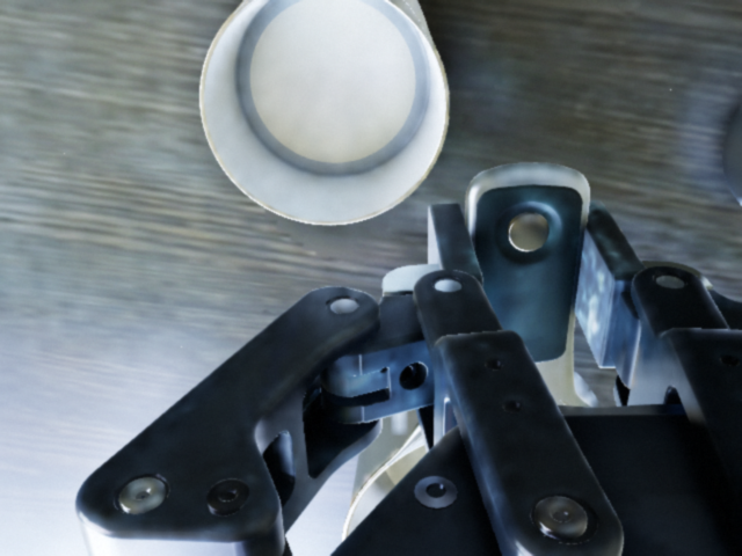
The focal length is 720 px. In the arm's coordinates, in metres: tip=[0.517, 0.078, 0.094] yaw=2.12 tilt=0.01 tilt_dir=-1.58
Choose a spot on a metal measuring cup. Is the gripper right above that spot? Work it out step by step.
Metal measuring cup: at (288, 124)
Spot straight below the gripper: (475, 132)
Offset right in the picture ~ -0.063 m
Offset up in the picture ~ 0.004 m
Picture right, in the arm's axes = (cos(yaw), sin(yaw)) = (cos(2.12), sin(2.12)) = (-0.522, 0.853)
Picture up, in the arm's axes = (-sin(yaw), cos(yaw)) = (-0.853, -0.522)
Move = offset right * picture right + offset up * picture up = -0.063 * (-0.522, 0.853) + 0.004 * (-0.853, -0.522) = (0.029, -0.056) m
New position = tip + move = (0.517, 0.078) + (0.029, -0.056) = (0.546, 0.022) m
Distance to move = sqrt(0.029**2 + (-0.056)**2) = 0.063 m
Lined up (within 0.02 m)? 0.063 >= 0.02, so no
